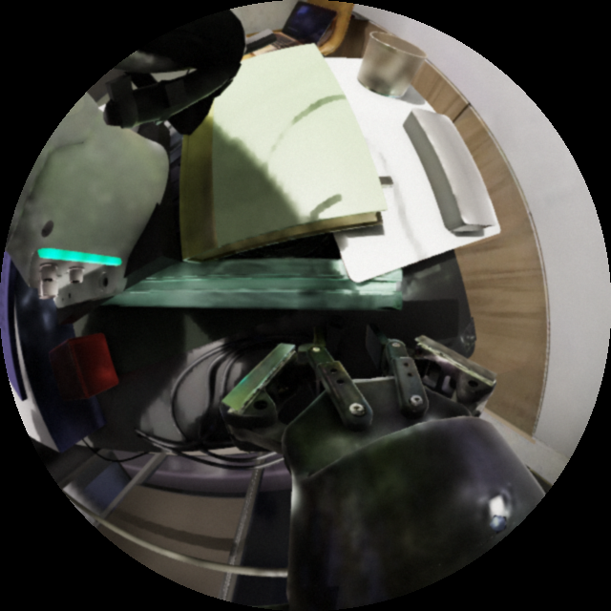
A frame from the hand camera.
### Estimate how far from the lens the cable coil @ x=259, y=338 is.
19.3 centimetres.

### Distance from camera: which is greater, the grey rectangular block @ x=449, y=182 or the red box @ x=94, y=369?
The red box.

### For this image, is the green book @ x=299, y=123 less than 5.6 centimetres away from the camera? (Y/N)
N.

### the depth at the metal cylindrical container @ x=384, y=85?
12.6 centimetres.

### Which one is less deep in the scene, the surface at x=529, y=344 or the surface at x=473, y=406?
The surface at x=473, y=406.

